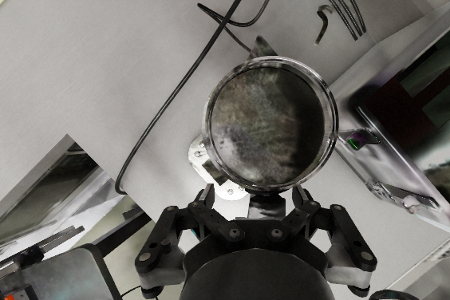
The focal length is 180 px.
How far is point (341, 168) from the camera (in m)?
0.411
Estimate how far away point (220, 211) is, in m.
0.423
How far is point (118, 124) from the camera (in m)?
0.409
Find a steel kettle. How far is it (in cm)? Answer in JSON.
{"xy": [266, 112], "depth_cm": 15.3}
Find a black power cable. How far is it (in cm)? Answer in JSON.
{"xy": [121, 174], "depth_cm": 38.0}
